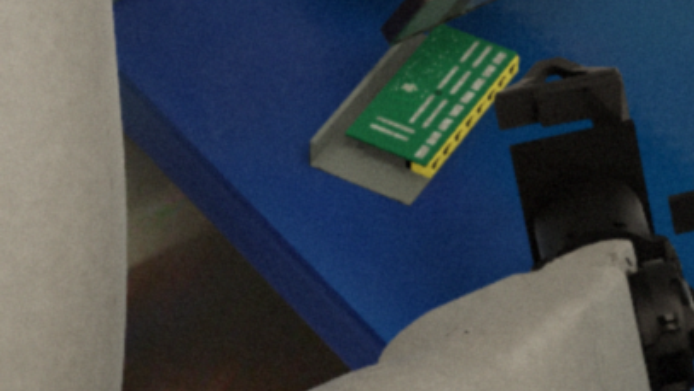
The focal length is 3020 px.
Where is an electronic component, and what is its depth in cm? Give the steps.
Pixel: (444, 64)
Endpoints: (368, 72), (458, 145)
Size in the image = √((458 - 368)² + (145 - 72)²) = 116 px
Physical size ≈ 7.4 cm
Depth = focal length · physical size / size in the image = 3020 · 7.4 / 116 = 192.7 cm
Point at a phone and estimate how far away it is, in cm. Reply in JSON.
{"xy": [428, 7], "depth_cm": 175.5}
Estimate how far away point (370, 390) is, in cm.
123.3
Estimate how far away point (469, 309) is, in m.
1.367
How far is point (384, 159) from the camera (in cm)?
181.8
